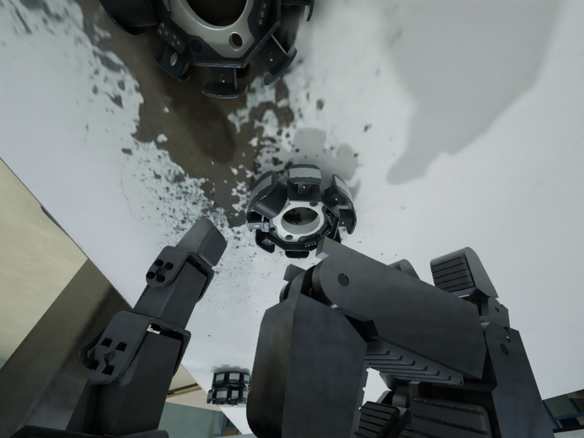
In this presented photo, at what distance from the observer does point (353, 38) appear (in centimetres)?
12.1

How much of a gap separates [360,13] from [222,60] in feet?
0.233

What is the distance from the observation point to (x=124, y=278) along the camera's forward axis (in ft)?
0.900

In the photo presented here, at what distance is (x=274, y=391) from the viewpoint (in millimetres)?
44

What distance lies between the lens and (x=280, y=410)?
0.128 ft

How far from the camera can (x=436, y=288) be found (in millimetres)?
65

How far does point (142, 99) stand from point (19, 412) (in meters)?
0.657

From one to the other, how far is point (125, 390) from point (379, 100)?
19.1 cm

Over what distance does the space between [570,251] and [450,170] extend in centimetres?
18.6

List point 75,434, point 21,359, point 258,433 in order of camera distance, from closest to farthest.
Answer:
1. point 258,433
2. point 75,434
3. point 21,359

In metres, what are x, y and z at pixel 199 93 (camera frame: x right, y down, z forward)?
(-0.055, -0.074, 0.139)

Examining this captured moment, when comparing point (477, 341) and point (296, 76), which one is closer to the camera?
point (477, 341)

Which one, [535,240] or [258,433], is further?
[535,240]

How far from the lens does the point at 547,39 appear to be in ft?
0.396

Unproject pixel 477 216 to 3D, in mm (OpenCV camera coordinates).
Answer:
(160, -2, 204)

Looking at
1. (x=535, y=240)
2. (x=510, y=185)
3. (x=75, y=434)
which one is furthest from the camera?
(x=535, y=240)

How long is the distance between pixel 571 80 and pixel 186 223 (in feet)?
0.913

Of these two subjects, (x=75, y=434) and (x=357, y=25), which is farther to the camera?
(x=357, y=25)

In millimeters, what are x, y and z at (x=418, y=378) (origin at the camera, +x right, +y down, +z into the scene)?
(34, 42, 62)

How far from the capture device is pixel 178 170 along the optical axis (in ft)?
0.575

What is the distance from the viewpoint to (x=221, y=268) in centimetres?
26.0

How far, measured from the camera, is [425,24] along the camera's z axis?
0.117m

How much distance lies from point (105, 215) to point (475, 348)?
259 mm
